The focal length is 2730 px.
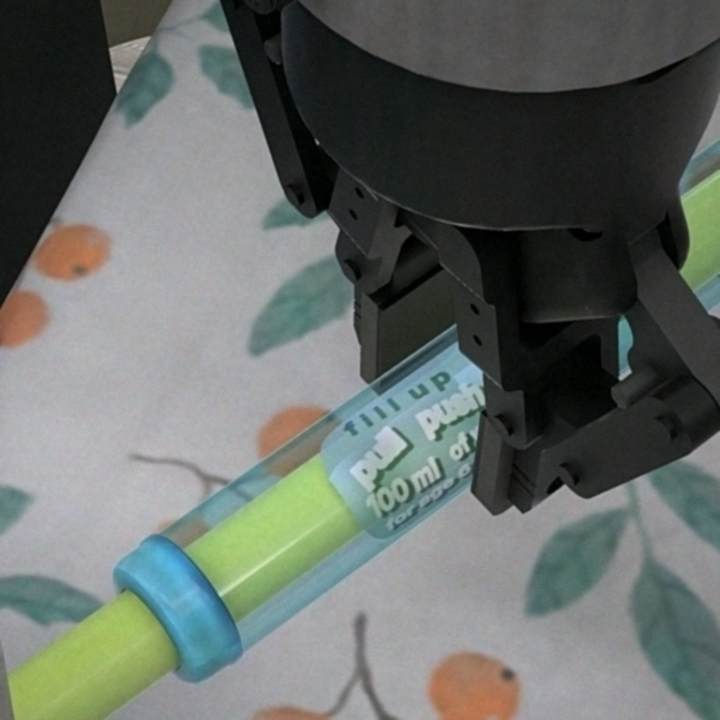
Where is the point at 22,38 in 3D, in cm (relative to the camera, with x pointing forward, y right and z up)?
(92.3, -11.4, 10.9)

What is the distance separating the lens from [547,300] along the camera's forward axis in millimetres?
479

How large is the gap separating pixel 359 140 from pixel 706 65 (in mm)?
56

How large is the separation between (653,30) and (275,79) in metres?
0.139

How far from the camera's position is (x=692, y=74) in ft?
1.400

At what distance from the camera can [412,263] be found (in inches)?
21.33

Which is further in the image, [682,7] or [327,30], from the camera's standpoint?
[327,30]

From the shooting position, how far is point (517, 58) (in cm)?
39.3

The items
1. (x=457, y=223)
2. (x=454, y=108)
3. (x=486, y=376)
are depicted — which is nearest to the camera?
(x=454, y=108)

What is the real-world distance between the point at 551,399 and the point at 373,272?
0.045 metres

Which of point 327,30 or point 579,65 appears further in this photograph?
point 327,30

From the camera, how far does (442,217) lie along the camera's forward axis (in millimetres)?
443

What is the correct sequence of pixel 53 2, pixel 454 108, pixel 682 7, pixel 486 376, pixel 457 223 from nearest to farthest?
pixel 682 7 → pixel 454 108 → pixel 457 223 → pixel 486 376 → pixel 53 2

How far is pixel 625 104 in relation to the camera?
0.420 meters

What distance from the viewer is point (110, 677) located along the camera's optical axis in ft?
1.726

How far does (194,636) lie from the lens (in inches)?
20.76

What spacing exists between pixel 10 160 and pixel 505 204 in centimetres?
53.0

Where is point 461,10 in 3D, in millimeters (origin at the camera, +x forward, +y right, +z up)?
(386, 14, 49)

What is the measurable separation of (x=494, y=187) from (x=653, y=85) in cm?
3.1

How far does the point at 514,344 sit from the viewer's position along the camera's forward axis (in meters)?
0.495

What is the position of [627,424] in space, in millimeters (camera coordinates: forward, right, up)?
(478, 47, -11)

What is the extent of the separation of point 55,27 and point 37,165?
5.2 centimetres

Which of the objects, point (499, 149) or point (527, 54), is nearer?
point (527, 54)
